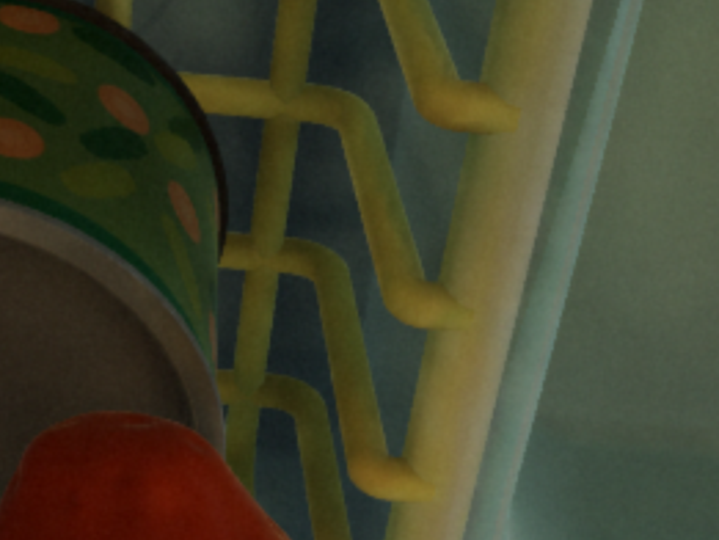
how far is pixel (706, 205) from pixel (4, 475) in real life
Reply in plain English.
Answer: Somewhere around 4.7 inches.
Depth check: is pixel (640, 282) in front of pixel (483, 89) from the camera's point of view? Return a boolean.
Answer: false
Determine whether pixel (20, 133) is located at a distance greater than 3 inches from the camera. Return a boolean.
Answer: true
What's the straight distance from pixel (422, 436) over to pixel (39, 130)? Reply in plain English.
Answer: Looks like 2.2 inches.
the depth at pixel (4, 475)? Reply in plain English.
Answer: 7.1 inches, roughly.
From the camera's point of view, is pixel (422, 436) or pixel (706, 205) farther away? Reply in plain English.
Answer: It would be pixel (706, 205).
